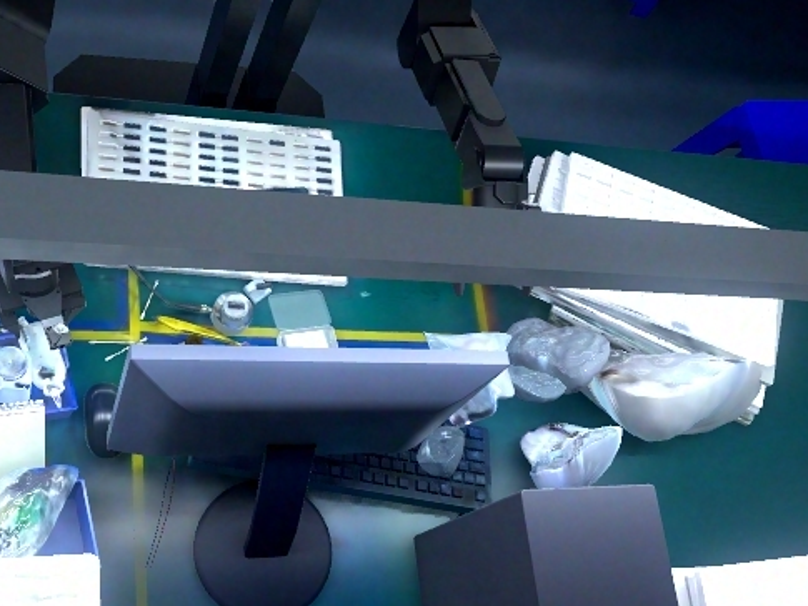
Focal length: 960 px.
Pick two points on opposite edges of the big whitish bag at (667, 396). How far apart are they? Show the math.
Physical size: about 28.3 cm
Endpoints: (583, 393), (754, 400)
Size in pixels = sqrt((754 - 583)^2 + (400 - 393)^2) = 171 px
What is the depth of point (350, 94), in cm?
254.8
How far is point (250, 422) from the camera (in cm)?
111.9
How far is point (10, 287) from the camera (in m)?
1.132
